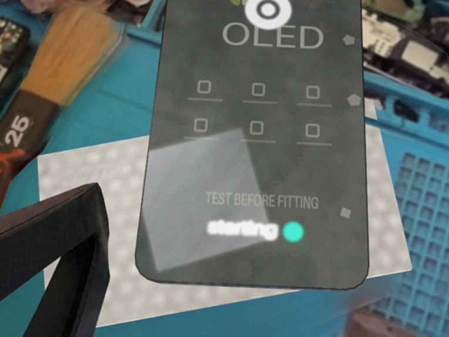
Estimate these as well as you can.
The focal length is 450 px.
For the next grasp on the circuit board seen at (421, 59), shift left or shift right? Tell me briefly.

I'd say right.

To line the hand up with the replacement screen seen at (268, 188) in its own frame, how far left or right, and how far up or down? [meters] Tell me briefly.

It's 0.010 m to the left and 0.022 m down.

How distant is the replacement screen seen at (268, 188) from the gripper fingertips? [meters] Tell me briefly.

Something like 0.047 m.

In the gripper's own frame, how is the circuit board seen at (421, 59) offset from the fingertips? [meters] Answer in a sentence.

Move the gripper 0.074 m to the right, 0.016 m down and 0.156 m forward.

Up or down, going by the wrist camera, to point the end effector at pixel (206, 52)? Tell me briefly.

Up, as the camera sees it.

